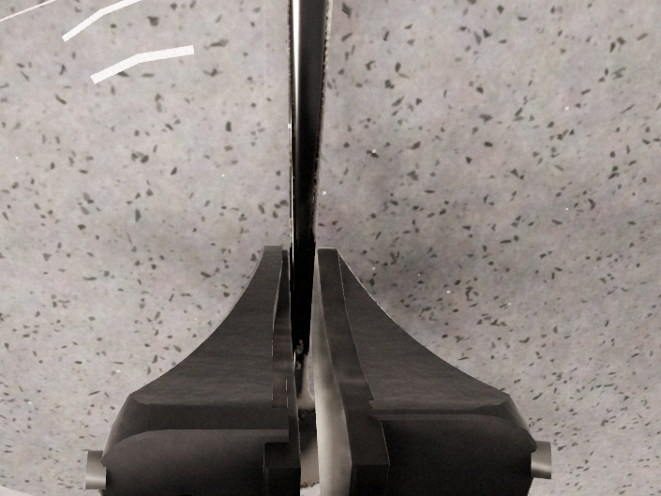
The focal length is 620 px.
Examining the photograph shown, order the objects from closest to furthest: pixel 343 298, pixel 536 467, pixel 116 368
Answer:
pixel 536 467
pixel 343 298
pixel 116 368

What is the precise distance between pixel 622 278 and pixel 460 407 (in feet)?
0.47

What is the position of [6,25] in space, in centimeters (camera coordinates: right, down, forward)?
(-7.3, -5.0, 13.4)

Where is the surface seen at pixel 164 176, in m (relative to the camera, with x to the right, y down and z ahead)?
(-0.043, -0.019, 0.160)

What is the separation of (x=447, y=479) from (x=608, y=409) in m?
0.18

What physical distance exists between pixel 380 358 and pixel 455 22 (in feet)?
0.30

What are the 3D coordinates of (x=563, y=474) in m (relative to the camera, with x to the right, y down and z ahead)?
(0.091, 0.089, 0.254)

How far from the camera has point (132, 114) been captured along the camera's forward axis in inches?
5.90

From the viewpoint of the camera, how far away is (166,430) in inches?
2.89

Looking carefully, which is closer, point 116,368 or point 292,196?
point 292,196

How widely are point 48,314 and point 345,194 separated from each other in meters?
0.09

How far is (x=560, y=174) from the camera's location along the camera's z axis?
0.18 m

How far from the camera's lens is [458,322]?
0.20 metres

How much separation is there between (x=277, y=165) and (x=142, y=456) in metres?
0.10

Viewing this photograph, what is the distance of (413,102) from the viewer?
16.0cm

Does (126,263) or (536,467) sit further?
(126,263)

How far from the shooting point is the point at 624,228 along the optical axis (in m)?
0.19

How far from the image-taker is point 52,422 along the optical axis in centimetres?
19.9

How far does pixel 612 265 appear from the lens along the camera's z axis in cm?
20.0

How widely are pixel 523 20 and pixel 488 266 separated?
0.234 feet

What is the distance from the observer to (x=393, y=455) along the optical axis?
81 mm

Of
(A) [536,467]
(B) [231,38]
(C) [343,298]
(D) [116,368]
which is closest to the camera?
(A) [536,467]

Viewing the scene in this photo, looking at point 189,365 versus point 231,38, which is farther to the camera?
point 231,38
